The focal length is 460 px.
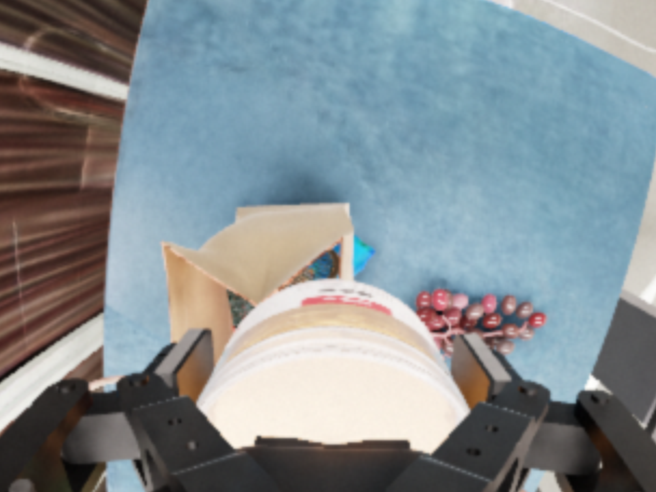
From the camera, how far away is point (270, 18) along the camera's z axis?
43.8 cm

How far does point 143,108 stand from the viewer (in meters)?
0.455

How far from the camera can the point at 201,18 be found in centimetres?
43.8

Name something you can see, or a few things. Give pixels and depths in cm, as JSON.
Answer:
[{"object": "round tub", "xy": [279, 313], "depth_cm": 13.4}, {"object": "dark red grapes", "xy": [497, 337], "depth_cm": 47.3}]

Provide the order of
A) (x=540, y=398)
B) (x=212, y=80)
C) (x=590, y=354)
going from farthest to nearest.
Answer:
(x=590, y=354)
(x=212, y=80)
(x=540, y=398)

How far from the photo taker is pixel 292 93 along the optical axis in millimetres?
452

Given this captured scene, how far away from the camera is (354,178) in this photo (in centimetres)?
46.5

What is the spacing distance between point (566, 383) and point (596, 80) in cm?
35.8

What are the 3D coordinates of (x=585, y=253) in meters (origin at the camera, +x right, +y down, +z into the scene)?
(0.294, 0.000, 0.471)

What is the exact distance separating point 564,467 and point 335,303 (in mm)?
78

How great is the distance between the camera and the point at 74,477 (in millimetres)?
89

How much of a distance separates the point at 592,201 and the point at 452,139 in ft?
0.584

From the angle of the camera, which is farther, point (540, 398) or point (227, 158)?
point (227, 158)

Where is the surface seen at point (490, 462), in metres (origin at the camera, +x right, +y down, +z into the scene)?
(0.027, 0.035, 0.067)

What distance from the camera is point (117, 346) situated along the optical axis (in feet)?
1.644

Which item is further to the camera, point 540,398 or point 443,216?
point 443,216

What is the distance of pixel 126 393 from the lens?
9.6 centimetres

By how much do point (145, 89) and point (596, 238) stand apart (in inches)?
20.55
